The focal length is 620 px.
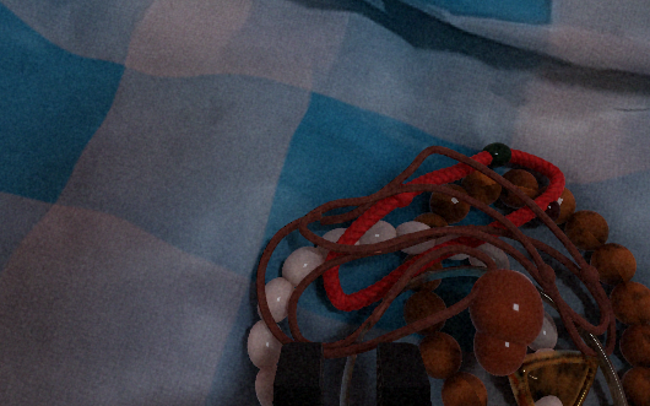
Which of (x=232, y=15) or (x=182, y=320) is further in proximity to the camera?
(x=232, y=15)

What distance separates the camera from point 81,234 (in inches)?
5.59

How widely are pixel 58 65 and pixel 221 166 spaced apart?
6.4cm

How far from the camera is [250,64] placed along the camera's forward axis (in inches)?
6.55

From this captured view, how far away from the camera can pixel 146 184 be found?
151 millimetres

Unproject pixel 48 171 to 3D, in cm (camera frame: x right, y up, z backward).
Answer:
(-6.7, 0.8, -15.1)

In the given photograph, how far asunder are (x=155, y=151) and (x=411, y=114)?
0.230ft

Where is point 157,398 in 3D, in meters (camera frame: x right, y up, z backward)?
(-0.037, -0.042, -0.142)

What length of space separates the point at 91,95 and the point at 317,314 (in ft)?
0.285

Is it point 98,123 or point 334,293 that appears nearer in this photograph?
point 334,293

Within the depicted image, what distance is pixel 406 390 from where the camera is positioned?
0.340 feet

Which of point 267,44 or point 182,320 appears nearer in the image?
point 182,320

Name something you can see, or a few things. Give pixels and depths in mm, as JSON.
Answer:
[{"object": "dark red cord necklace", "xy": [512, 309], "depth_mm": 124}, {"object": "thin metal bangle", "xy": [588, 339], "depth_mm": 142}, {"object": "red braided string bracelet", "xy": [548, 200], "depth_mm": 152}]

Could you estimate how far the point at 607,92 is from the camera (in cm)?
16.8

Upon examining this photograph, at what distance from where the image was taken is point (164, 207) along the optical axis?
14.8cm

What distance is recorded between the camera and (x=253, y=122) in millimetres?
158

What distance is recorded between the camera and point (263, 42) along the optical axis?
0.171 m

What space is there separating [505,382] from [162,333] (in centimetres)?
7.9
